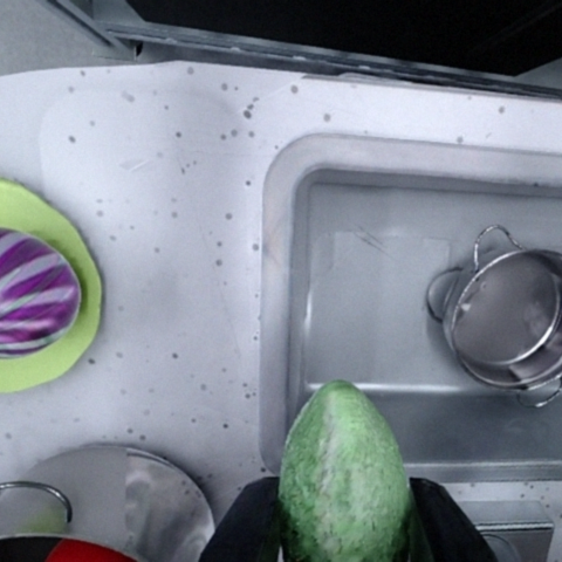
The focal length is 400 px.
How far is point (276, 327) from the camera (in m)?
0.19
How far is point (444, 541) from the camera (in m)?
0.10
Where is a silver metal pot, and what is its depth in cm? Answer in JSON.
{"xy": [530, 331], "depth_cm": 28.1}
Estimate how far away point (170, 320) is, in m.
0.19
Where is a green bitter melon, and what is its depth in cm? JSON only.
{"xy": [331, 446], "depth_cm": 11.0}
